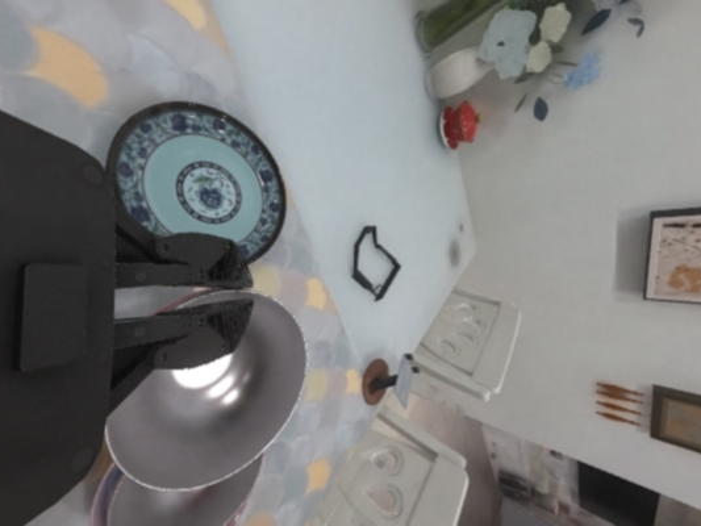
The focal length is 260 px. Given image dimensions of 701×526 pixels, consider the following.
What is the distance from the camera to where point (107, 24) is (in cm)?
24.3

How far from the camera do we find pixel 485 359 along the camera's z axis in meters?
0.720

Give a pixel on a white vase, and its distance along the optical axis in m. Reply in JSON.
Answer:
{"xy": [459, 79], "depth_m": 0.673}

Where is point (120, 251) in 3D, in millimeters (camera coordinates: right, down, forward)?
(-83, -4, 93)

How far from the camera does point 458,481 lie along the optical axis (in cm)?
50.4

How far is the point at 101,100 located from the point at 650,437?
1.729 meters

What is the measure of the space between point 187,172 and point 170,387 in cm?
21.3

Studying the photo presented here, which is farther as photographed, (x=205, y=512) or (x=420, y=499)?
(x=420, y=499)

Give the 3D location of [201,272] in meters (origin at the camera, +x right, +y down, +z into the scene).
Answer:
(-0.071, 0.005, 0.122)

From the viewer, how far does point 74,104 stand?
22.8 cm

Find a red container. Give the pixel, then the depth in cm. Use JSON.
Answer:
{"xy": [466, 115], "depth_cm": 69.9}

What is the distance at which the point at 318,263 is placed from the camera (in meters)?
0.436

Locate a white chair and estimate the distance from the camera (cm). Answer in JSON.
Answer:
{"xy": [503, 326], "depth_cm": 80.3}

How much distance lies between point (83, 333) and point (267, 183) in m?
0.314

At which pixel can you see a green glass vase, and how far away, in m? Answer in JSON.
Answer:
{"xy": [438, 20], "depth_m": 0.617}

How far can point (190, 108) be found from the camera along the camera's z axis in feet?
0.882

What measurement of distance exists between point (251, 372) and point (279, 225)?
0.188 m

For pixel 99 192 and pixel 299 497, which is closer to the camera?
pixel 99 192

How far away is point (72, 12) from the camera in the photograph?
22.7cm

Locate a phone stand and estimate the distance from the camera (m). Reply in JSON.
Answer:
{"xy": [375, 376], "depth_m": 0.545}

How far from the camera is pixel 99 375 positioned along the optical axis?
0.207 ft

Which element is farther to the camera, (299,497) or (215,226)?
(299,497)
